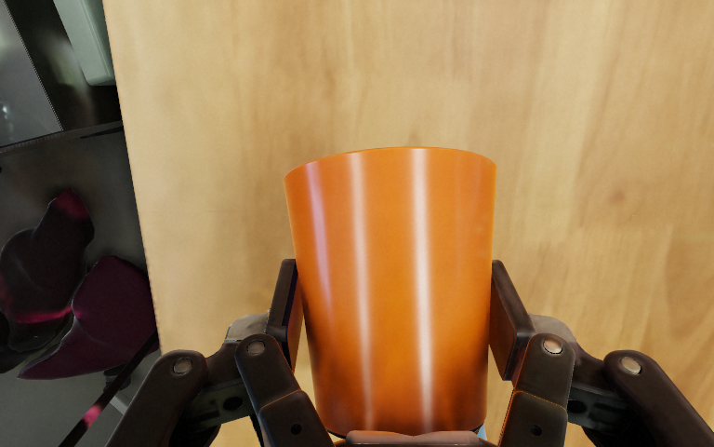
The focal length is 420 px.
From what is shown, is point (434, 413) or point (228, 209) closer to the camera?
point (434, 413)

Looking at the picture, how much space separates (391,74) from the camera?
26.4 cm

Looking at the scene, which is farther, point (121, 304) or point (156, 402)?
point (121, 304)

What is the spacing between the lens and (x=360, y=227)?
0.12m

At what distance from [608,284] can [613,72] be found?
5.98 inches

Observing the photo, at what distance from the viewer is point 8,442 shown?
4.304ft

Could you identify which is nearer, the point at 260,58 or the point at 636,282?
the point at 260,58

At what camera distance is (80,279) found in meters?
1.04

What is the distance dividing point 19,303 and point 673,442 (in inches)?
50.19

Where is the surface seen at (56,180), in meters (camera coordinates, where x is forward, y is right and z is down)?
(1.042, -0.743, -0.107)

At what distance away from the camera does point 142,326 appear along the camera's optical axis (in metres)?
1.08

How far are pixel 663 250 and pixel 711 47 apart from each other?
0.14m

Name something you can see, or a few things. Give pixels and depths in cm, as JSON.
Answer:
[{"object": "orange cup", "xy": [381, 229], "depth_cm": 12.0}]

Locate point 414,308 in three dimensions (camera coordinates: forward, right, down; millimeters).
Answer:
(120, 16, 24)

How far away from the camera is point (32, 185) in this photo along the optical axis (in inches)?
41.16

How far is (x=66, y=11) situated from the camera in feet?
1.81

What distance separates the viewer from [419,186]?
0.395 ft

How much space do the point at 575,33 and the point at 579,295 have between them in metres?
0.18
